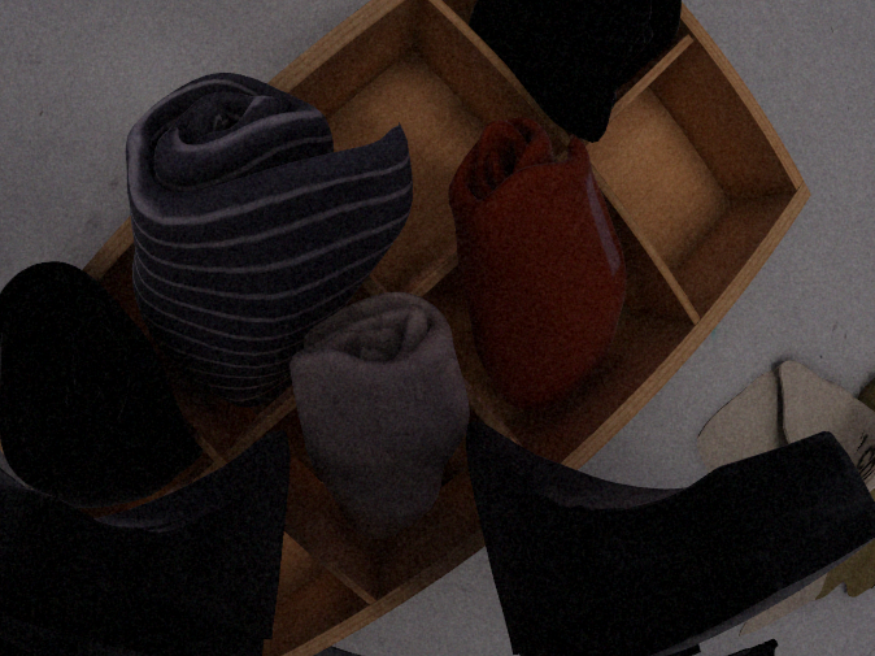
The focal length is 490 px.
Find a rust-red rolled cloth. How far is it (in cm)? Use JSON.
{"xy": [513, 240], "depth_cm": 10.8}
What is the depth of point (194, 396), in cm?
15.7
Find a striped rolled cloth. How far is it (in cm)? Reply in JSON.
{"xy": [222, 304], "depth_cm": 11.7}
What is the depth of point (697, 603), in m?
0.036
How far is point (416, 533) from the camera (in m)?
0.171
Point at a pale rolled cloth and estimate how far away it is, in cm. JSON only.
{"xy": [406, 412], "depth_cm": 12.1}
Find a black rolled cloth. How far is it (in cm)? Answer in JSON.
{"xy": [62, 409], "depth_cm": 12.3}
